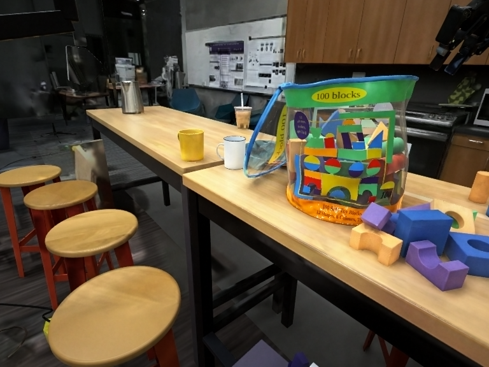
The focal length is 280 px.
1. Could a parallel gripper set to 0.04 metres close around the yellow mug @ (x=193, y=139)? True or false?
False.
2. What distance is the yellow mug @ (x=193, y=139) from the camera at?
0.953 metres.
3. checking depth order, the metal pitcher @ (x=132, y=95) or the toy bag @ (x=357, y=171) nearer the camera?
The toy bag.
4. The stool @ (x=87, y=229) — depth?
1.140 metres.
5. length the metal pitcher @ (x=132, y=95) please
0.221 metres.
